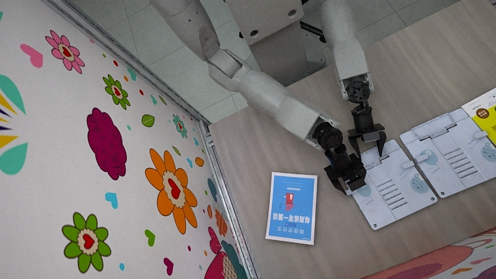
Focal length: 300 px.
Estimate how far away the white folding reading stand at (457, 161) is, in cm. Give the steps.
Physical size ~ 23.1 cm
Edges: (434, 118), (471, 186)
Size in pixels = sqrt((471 - 434)**2 + (186 - 118)**2) = 77 px
Distance from the camera = focal length * physical size / size in pixels = 300 * 23.1 / 77 = 90.0 cm
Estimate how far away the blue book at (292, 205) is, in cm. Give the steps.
Physical size ~ 22.3 cm
Edges: (289, 241), (296, 173)
Size in pixels = sqrt((296 - 289)**2 + (241 - 173)**2) = 68 px
Distance from the camera = focal length * physical size / size in pixels = 300 * 22.3 / 68 = 98.4 cm
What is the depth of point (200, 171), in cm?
107.1
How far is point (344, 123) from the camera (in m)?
1.06
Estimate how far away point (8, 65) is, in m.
0.47
